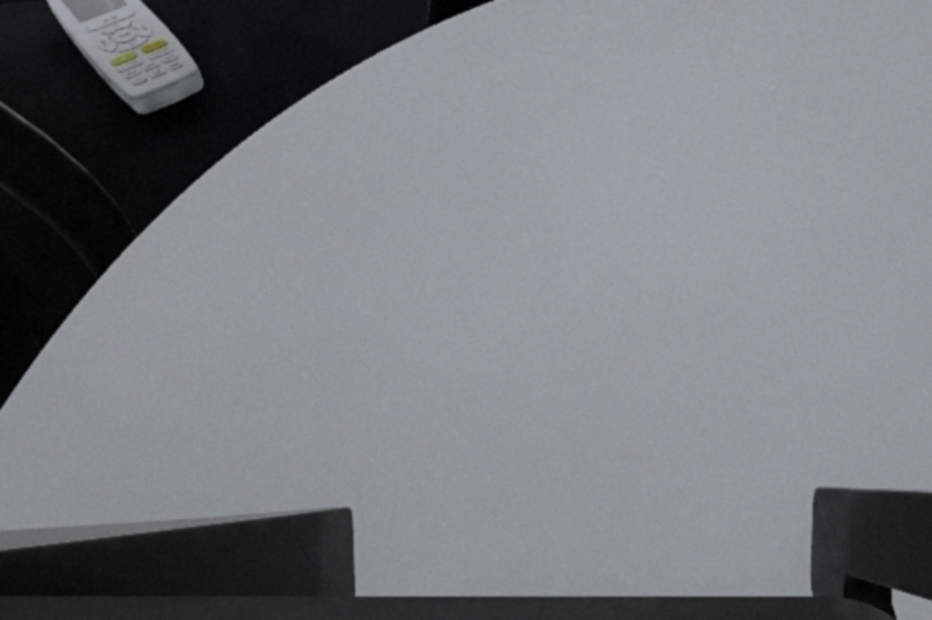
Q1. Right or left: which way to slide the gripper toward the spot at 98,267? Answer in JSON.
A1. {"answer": "left"}

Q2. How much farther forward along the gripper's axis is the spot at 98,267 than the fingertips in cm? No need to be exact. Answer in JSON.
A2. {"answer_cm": 31}

